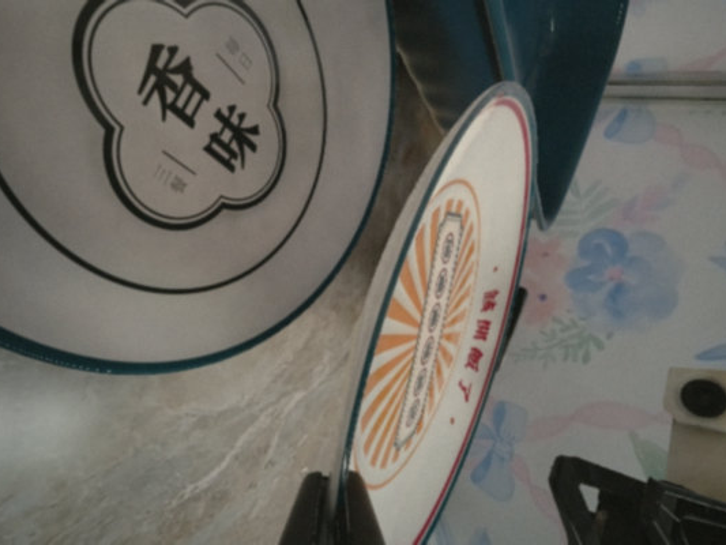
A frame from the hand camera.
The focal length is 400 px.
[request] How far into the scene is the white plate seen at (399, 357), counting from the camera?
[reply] 12.9 centimetres.
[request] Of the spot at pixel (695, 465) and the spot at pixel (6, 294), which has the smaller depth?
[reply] The spot at pixel (6, 294).
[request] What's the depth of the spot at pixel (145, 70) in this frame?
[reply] 10.6 centimetres.
